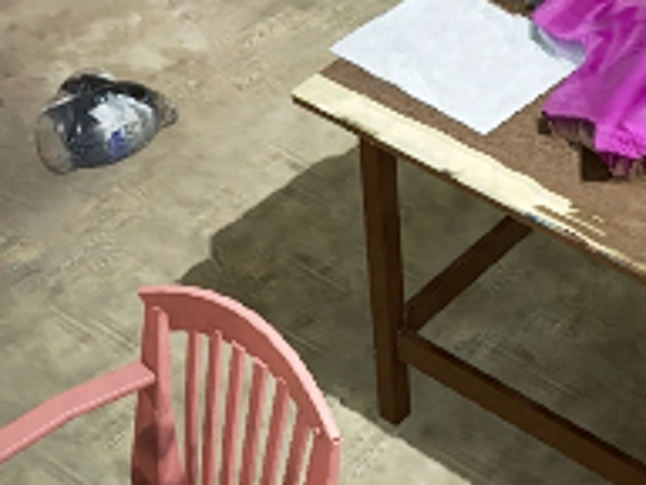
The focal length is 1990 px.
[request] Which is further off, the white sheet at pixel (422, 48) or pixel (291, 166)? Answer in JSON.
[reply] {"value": "pixel (291, 166)"}
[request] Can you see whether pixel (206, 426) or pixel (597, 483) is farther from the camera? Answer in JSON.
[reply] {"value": "pixel (597, 483)"}
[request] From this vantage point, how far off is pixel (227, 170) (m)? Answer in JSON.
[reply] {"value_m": 4.43}
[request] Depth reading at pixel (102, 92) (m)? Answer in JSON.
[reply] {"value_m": 4.45}
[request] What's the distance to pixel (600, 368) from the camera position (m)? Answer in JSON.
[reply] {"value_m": 3.90}
